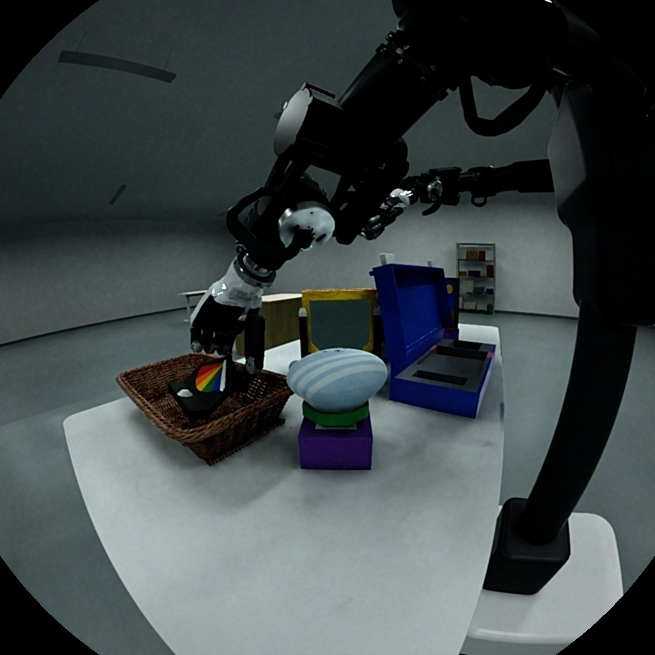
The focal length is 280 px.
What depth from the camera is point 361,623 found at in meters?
0.100

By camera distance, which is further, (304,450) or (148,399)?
(148,399)

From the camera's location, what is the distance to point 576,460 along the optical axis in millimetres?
311

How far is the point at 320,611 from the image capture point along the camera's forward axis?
111 millimetres

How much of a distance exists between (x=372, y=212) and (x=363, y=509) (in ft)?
0.895

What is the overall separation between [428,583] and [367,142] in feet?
1.033

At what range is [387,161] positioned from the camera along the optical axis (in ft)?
0.597

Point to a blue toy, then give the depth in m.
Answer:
[345,380], 0.245 m

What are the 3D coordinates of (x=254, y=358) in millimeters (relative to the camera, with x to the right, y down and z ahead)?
(-89, 38, 324)

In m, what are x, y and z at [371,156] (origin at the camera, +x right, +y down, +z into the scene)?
(0.033, -0.126, 0.174)

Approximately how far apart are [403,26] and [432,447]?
0.396m

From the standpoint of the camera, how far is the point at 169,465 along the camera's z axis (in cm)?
25.8

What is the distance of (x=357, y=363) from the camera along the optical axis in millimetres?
261

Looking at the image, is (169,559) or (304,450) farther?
(304,450)

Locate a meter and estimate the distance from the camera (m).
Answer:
[199,387], 0.332 m

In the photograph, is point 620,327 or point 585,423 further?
point 585,423

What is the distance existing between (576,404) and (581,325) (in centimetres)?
13.7

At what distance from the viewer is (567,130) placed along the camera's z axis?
227 mm

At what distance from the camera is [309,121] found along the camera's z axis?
140mm
